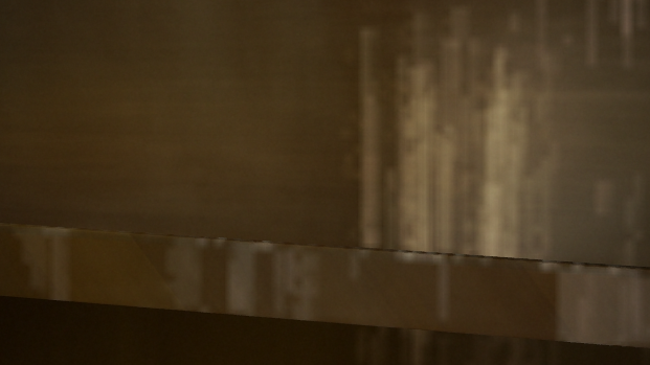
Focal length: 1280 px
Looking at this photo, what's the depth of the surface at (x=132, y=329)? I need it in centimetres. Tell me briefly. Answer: The camera is 44.2 cm from the surface at (x=132, y=329).
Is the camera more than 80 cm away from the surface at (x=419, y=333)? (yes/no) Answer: No
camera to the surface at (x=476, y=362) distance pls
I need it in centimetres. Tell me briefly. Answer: Approximately 42.0 cm.
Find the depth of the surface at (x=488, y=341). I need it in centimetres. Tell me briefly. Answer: The surface at (x=488, y=341) sits about 41.8 cm away.
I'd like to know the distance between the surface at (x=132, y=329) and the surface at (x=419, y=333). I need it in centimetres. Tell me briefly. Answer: Looks like 10.0 cm.
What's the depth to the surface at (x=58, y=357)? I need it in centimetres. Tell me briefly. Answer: Its depth is about 45.0 cm.
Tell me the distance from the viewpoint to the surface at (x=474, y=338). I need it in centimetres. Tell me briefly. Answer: It's roughly 41.8 cm from the lens.
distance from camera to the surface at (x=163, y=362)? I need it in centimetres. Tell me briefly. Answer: It's roughly 44.3 cm from the lens.
